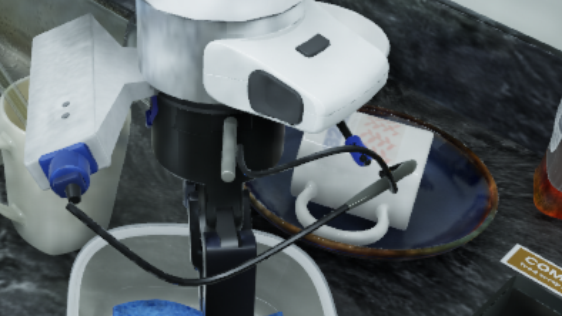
the surface at (508, 252) depth value ... 33 inches
the surface at (50, 221) minus the surface at (210, 221) depth ... 7 inches
real distance the surface at (508, 252) to the clear straw at pixel (9, 84) ... 17 inches
closest between the surface at (190, 190) and the surface at (320, 120) ... the surface at (320, 120)
farther one between the clear straw at pixel (9, 84) and the surface at (367, 313) ... the surface at (367, 313)
the surface at (7, 261) depth value ... 29 inches
